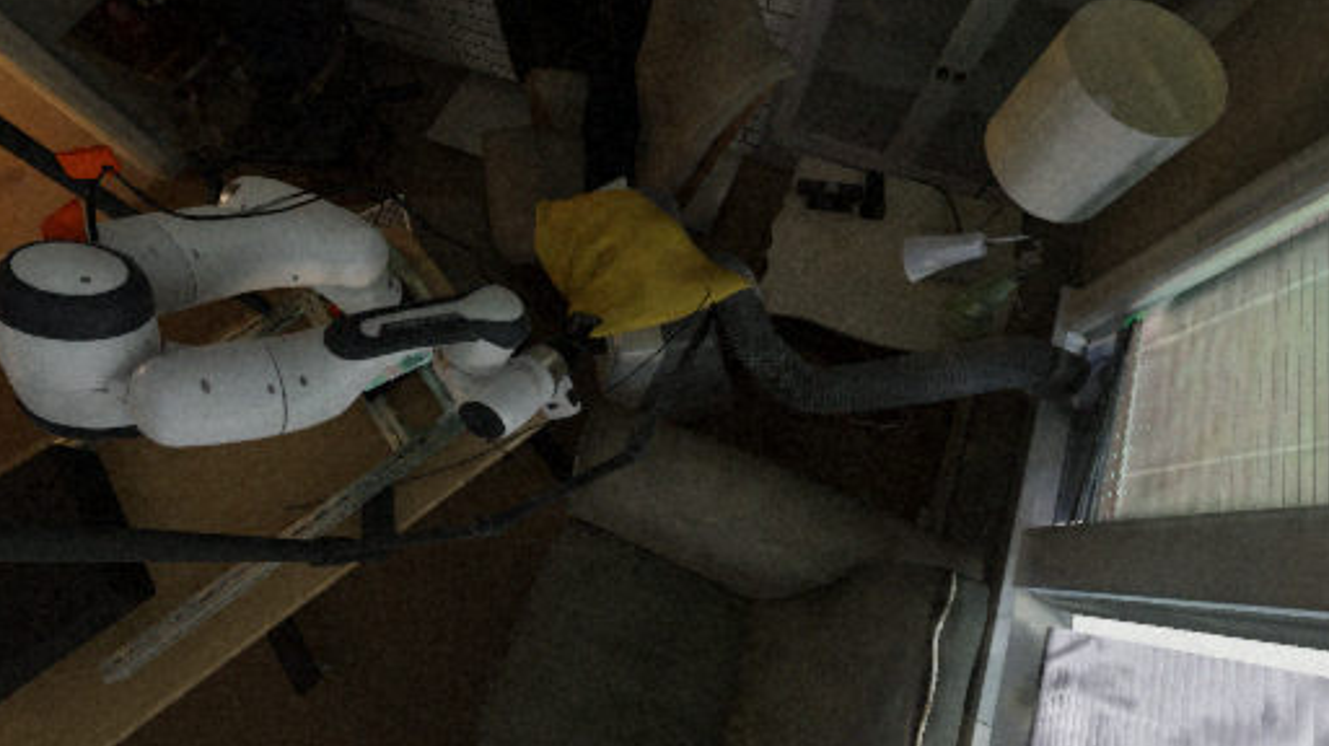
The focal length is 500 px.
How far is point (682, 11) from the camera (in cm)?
127.4
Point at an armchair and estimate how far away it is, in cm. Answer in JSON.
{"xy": [690, 89], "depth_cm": 125.7}
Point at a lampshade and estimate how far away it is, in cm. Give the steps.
Pixel: (1169, 86)
Edges: (1036, 64), (1129, 187)
Apparent span = √((1129 − 1036)² + (187 − 64)²) = 154 px
Real span ≈ 28.1 cm
Distance from the camera = focal length × real span ÷ apparent span = 500 × 28.1 ÷ 154 = 91.2 cm
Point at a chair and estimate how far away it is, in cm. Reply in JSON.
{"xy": [309, 58], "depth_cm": 184.5}
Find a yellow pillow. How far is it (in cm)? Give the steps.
Pixel: (638, 283)
Edges: (627, 189), (658, 323)
Apparent span = √((658 − 627)² + (323 − 189)²) = 138 px
Real span ≈ 28.9 cm
Distance from the camera = focal length × real span ÷ apparent span = 500 × 28.9 ÷ 138 = 104.7 cm
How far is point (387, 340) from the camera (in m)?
0.58
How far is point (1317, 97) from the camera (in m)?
0.97
